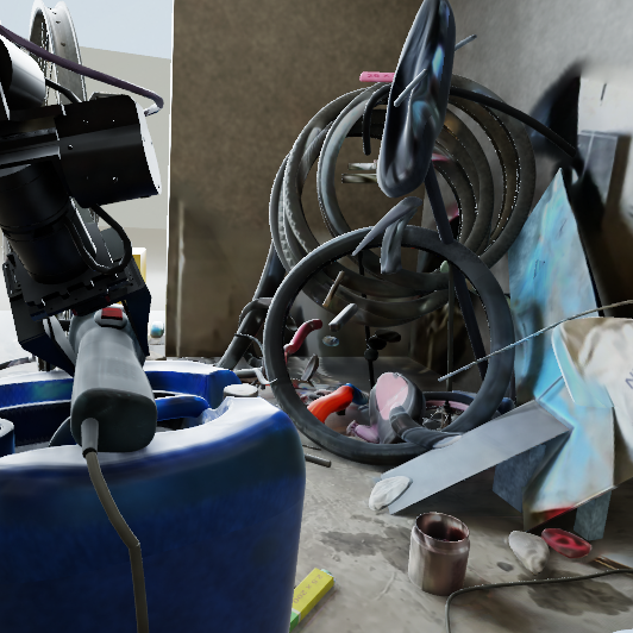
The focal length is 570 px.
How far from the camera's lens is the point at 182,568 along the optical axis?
15.98 inches

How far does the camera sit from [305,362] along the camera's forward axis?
89.98 inches

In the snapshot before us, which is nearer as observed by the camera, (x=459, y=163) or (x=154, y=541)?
(x=154, y=541)

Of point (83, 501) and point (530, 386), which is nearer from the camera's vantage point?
point (83, 501)

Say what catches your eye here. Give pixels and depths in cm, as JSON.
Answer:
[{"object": "stone", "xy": [527, 547], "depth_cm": 109.1}, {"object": "long grey strip", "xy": [433, 472], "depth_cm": 128.2}, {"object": "grinder cord", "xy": [143, 614], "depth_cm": 31.7}, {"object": "open paint tin", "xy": [437, 545], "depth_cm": 95.3}, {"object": "black tyre", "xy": [290, 290], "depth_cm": 161.8}]

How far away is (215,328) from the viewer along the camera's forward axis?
223.3 cm

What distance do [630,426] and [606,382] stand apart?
0.313 feet

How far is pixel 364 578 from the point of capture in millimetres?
994

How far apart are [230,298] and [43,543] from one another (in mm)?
1894

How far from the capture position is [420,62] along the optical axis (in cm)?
126.5

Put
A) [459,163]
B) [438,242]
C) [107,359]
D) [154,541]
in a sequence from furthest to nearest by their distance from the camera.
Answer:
[459,163], [438,242], [107,359], [154,541]

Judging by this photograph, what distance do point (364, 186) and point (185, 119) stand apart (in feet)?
2.430

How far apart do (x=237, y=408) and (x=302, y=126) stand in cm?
184.6

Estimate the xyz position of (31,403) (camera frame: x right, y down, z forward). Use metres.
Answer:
(-0.266, 0.081, 0.518)

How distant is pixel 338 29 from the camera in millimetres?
2122

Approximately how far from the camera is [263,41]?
6.745 ft

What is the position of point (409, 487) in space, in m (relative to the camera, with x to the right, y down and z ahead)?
(0.206, 0.379, 1.270)

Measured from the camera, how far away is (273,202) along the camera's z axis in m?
1.771
